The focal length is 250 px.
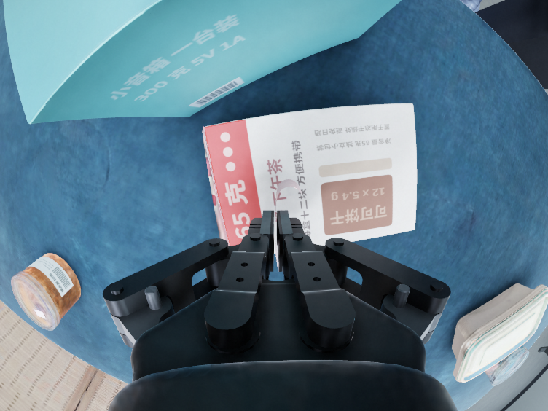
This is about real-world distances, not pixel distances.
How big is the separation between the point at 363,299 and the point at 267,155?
0.351 feet

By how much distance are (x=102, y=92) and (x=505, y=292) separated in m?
0.50

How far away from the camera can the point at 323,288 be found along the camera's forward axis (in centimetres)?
7.2

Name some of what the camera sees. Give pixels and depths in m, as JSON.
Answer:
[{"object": "cream lidded food container", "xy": [461, 340], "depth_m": 0.261}]

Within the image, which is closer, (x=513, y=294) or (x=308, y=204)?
(x=308, y=204)

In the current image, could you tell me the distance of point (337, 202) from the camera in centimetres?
17.4

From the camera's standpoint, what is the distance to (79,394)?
0.50m

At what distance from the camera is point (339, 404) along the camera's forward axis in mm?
21

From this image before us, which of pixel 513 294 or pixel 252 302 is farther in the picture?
pixel 513 294

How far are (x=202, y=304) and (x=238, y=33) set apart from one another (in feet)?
0.32

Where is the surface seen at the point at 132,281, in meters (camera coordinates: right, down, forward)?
(-0.051, 0.028, 0.080)

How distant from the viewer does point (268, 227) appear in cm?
13.0

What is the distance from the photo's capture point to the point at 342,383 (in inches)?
0.94

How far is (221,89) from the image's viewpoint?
0.534ft

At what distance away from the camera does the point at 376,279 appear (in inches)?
3.51

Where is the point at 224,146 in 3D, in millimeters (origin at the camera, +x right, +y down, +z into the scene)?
(-33, -39, 162)

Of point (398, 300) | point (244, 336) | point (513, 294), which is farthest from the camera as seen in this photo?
point (513, 294)

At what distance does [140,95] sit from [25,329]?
1062 millimetres
